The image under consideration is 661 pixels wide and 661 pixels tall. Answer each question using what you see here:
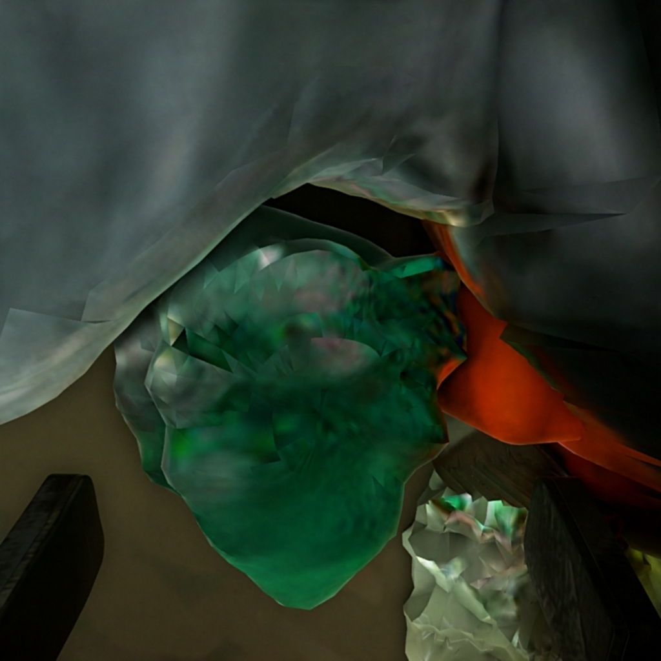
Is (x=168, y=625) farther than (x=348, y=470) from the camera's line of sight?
Yes

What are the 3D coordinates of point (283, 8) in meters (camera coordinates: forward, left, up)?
(0.064, 0.005, 0.033)

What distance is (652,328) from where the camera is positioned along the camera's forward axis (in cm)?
9.4

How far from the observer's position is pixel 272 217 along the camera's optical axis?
11.7 cm

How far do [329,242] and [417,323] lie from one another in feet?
0.095

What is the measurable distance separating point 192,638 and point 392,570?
5.8 centimetres

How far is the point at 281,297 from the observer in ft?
0.349

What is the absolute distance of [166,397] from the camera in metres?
0.105

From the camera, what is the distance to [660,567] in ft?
0.515

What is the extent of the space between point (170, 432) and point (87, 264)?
0.180ft

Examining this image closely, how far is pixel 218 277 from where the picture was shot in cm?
10.7

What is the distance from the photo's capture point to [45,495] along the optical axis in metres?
0.108

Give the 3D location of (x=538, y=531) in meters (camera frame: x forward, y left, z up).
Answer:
(0.114, -0.039, -0.037)

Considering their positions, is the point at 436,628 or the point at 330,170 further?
the point at 436,628

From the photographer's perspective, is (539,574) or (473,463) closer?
(539,574)

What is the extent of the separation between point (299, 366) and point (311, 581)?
0.044m

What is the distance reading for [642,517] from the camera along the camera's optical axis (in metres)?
0.144
